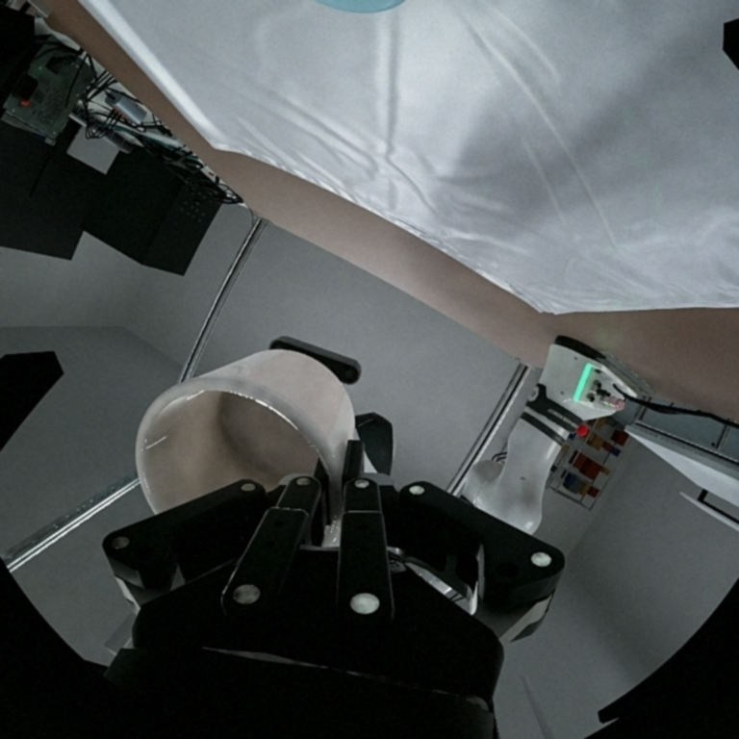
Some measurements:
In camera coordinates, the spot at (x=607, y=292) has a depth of 366 millimetres.
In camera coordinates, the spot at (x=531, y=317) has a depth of 689 millimetres.
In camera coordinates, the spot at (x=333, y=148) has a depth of 400 millimetres.
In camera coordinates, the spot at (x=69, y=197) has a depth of 870 millimetres.
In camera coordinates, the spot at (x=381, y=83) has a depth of 233 millimetres.
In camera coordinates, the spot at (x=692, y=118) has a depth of 104 millimetres.
